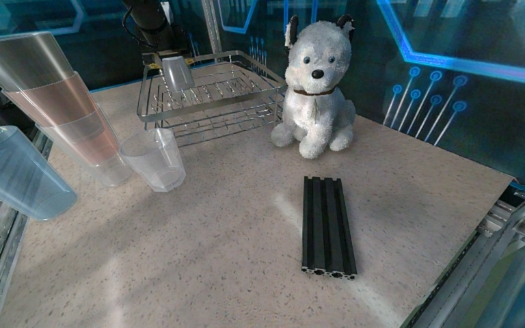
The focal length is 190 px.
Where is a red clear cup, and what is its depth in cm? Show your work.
Pixel: (68, 100)
Opposite edges: (46, 85), (56, 125)
Apparent size = sqrt((56 - 46)^2 + (125 - 85)^2) = 41 px
Actual size: about 5.5 cm
Distance from the camera = focal length * actual size / apparent size = 190 * 5.5 / 41 = 25.5 cm
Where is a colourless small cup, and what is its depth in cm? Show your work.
Pixel: (166, 167)
Opposite edges: (142, 131), (162, 191)
Apparent size = sqrt((162 - 142)^2 + (191 - 131)^2) = 63 px
Actual size: about 11.4 cm
Distance from the camera = focal length * actual size / apparent size = 190 * 11.4 / 63 = 34.4 cm
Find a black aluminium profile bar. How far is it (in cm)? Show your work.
Pixel: (322, 221)
Opposite edges: (302, 228), (349, 228)
Apparent size = 349 - 302 = 47 px
Actual size: about 6.1 cm
Distance from the camera = focal length * actual size / apparent size = 190 * 6.1 / 47 = 24.7 cm
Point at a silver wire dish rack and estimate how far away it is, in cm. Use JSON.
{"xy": [271, 92], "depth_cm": 39.5}
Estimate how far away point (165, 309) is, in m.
0.219
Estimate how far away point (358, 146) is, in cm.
41.2
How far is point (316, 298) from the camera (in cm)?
21.6
